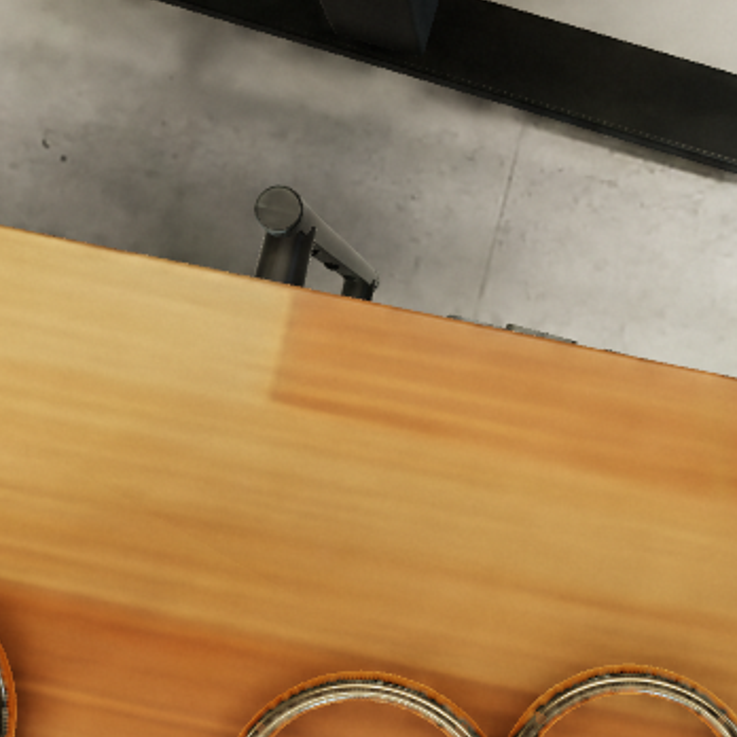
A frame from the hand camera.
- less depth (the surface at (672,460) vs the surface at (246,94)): The surface at (672,460).
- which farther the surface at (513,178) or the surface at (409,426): The surface at (513,178).
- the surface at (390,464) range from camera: 12.0 cm.
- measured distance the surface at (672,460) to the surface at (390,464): 3.7 cm.
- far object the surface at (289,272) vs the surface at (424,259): The surface at (424,259).
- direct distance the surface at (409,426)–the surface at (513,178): 60.3 cm.
